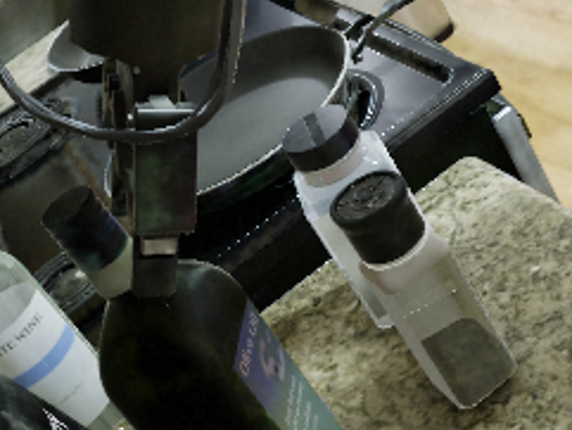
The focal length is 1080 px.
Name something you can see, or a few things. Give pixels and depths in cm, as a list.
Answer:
- small spice jar [471,371]: 72.5 cm

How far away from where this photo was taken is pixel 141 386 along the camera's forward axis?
0.576 m

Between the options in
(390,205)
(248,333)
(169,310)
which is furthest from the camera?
(390,205)

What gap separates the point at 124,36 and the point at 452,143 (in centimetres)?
53.2

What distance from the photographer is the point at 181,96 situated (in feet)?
1.723

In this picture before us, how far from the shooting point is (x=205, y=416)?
23.00 inches

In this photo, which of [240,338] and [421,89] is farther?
[421,89]

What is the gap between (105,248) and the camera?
0.552 m

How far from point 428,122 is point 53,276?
417 millimetres

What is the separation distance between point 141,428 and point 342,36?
547 millimetres

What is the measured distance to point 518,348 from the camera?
0.760m

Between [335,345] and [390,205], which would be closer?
[390,205]

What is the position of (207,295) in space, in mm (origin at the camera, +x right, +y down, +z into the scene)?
(-42, 43, 584)

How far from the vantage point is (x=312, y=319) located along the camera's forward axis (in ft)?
2.978

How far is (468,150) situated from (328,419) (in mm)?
394

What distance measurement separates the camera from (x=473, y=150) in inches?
38.65

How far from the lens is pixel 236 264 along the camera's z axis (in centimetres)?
93.1

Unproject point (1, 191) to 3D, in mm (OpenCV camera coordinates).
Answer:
(-354, -30, 1352)
